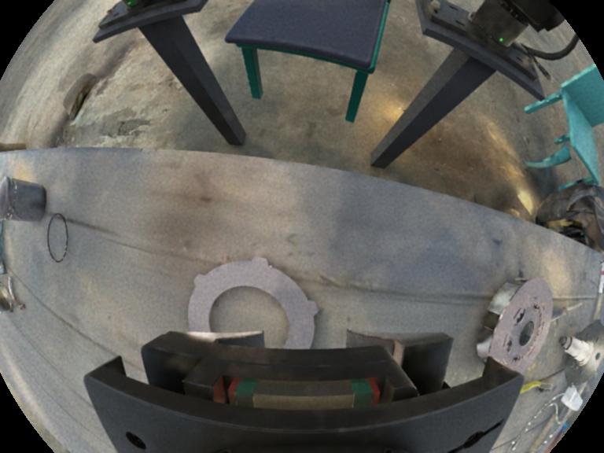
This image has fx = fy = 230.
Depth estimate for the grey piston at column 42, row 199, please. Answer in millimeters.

Somewhere near 162 mm.

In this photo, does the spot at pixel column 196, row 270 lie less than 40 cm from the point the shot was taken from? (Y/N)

Y

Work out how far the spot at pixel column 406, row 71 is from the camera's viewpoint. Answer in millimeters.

Roughly 825 mm.

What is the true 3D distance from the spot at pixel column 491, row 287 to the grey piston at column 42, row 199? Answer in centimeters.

Around 52.4 cm.

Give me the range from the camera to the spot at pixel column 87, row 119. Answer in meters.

I'd say 0.797 m.

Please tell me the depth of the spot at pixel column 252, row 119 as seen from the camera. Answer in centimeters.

The depth is 77.5 cm.

